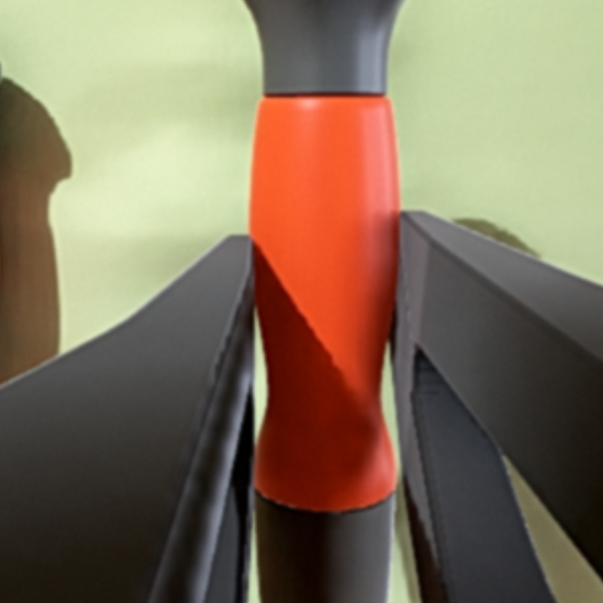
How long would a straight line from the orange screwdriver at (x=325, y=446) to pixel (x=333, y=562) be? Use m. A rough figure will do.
0.01 m
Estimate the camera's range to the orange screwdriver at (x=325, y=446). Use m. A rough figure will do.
0.09 m
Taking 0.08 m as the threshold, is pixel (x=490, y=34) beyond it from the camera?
yes
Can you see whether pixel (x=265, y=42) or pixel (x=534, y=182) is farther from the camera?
pixel (x=534, y=182)
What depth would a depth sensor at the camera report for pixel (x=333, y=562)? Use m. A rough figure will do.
0.09 m
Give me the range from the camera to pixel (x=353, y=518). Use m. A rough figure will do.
0.09 m
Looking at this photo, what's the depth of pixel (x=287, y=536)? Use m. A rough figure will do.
0.09 m
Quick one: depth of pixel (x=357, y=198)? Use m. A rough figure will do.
0.08 m
